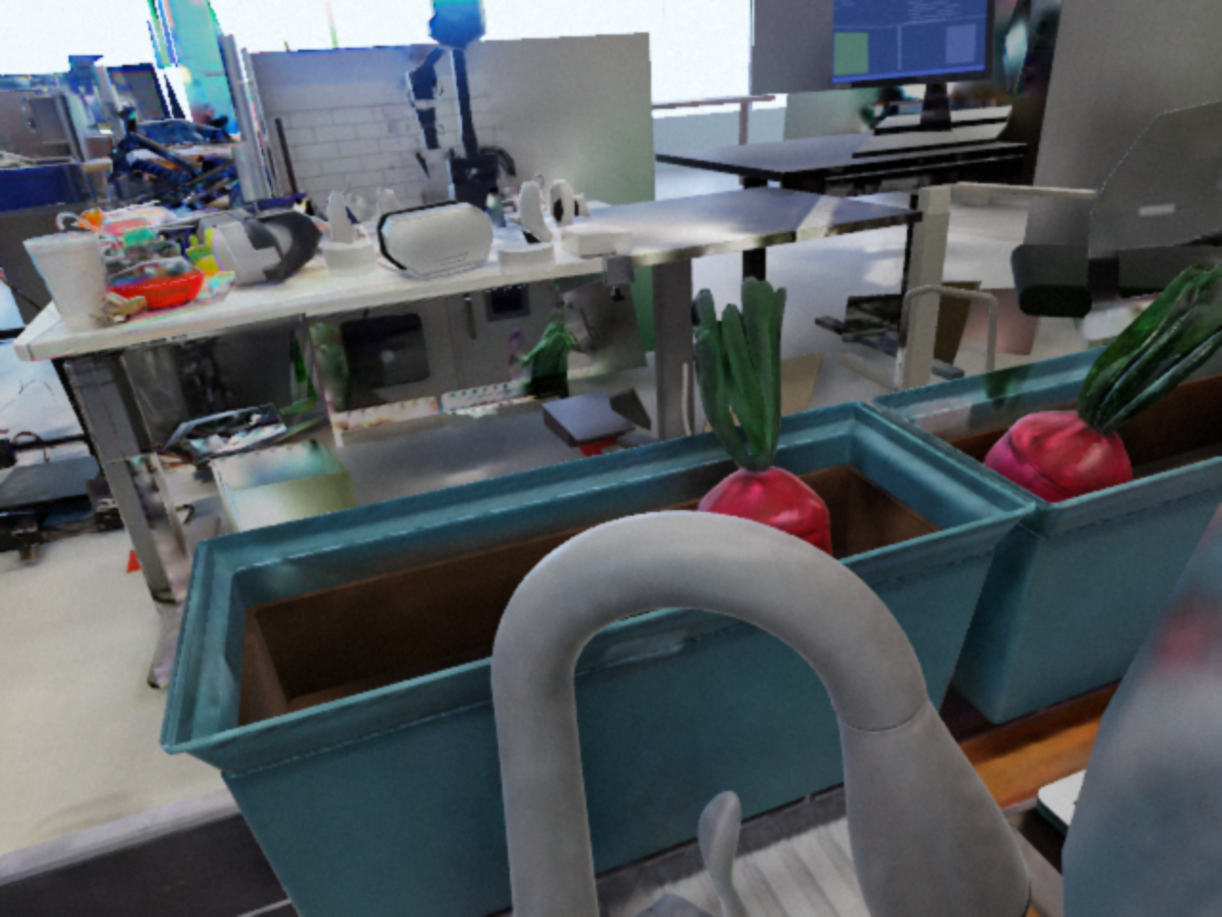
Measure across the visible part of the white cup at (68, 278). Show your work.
Physical size ≈ 14.5 cm
Opposite edges: (59, 233), (79, 332)
Size in the image = √((79 - 59)² + (332 - 233)²) = 101 px
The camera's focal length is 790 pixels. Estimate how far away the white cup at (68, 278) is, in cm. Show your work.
Depth = focal length · physical size / size in the image = 790 · 14.5 / 101 = 113.4 cm
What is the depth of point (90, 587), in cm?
162.1
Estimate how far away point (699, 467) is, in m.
0.316
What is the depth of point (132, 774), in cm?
115.7
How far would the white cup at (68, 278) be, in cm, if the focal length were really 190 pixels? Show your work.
Depth = focal length · physical size / size in the image = 190 · 14.5 / 101 = 27.3 cm
